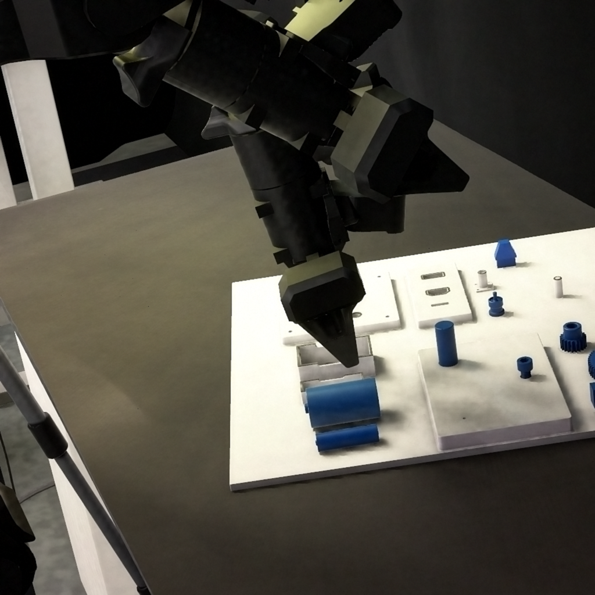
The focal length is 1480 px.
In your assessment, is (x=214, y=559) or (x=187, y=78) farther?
(x=214, y=559)

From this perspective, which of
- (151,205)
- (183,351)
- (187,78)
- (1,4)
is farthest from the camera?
(151,205)

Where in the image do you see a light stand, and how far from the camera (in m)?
(12, 382), 1.843 m

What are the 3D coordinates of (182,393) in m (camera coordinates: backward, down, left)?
(-1.326, 0.085, 0.102)

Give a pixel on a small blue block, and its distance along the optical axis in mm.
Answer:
[502,250], 1436 mm

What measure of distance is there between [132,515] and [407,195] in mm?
639

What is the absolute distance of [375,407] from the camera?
120.5 centimetres

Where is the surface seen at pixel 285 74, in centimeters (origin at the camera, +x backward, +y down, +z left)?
(-88.0, -13.2, 0.7)

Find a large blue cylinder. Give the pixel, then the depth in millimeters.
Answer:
(325, 413), 1204 millimeters

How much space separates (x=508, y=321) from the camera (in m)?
1.342

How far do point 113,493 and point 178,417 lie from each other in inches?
4.69

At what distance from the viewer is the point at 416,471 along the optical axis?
115.2 cm

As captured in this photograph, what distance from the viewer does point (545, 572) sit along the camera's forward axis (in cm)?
101.3

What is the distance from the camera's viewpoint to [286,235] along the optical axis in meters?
1.156

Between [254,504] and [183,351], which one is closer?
[254,504]

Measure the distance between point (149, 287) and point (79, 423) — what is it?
273 mm

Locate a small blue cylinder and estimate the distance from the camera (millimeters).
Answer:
[337,437], 1179 millimeters

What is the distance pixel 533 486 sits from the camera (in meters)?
1.110

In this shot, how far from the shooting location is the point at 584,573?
1005 mm

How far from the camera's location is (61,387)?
4.498ft

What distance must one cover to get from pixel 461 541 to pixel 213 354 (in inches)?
15.72
